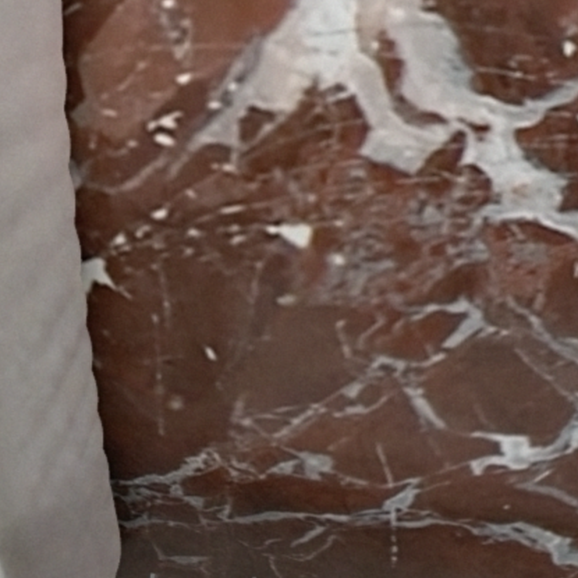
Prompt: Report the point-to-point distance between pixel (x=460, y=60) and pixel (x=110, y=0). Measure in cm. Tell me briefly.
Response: From pixel (x=460, y=60) to pixel (x=110, y=0) it is 6.8 centimeters.

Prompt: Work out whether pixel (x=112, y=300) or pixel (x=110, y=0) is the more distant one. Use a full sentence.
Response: Between pixel (x=112, y=300) and pixel (x=110, y=0), the more distant from the lens is pixel (x=112, y=300).

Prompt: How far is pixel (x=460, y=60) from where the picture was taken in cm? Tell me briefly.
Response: The camera is separated from pixel (x=460, y=60) by 11.3 centimeters.

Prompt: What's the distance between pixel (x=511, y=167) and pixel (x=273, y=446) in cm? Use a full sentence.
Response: The actual distance between pixel (x=511, y=167) and pixel (x=273, y=446) is close to 8.5 centimeters.

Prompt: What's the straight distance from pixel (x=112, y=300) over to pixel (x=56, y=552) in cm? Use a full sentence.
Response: The real-world distance between pixel (x=112, y=300) and pixel (x=56, y=552) is approximately 5.8 centimeters.

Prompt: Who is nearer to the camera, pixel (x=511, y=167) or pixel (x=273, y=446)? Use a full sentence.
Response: For pixel (x=511, y=167) versus pixel (x=273, y=446), closer to the camera is pixel (x=511, y=167).

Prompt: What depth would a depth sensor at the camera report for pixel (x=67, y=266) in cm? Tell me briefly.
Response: The scene depth at pixel (x=67, y=266) is 12.5 centimeters.

